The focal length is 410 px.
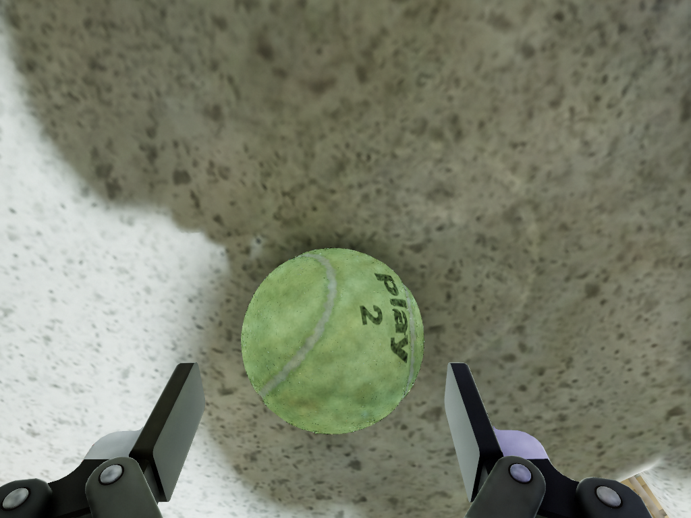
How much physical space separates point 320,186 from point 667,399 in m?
0.202

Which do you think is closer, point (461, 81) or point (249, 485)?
point (461, 81)

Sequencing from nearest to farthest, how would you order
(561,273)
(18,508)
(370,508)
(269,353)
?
1. (18,508)
2. (269,353)
3. (561,273)
4. (370,508)

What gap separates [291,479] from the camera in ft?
0.741

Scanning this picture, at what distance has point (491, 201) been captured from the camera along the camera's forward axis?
16.4 centimetres

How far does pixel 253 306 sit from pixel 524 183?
0.115 metres

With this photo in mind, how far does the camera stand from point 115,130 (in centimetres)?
15.5

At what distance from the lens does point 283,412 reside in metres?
0.129

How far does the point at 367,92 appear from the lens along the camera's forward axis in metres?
0.149

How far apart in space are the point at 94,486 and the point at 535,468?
106mm

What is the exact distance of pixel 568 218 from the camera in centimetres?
16.7

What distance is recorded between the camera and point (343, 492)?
0.753 ft

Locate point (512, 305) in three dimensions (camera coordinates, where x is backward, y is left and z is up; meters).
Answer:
(-0.183, -0.075, -0.021)

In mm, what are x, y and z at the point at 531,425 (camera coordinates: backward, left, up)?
(-210, -96, -86)

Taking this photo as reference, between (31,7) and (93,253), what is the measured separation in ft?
0.299

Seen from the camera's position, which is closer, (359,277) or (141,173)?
(359,277)

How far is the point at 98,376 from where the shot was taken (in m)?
0.199
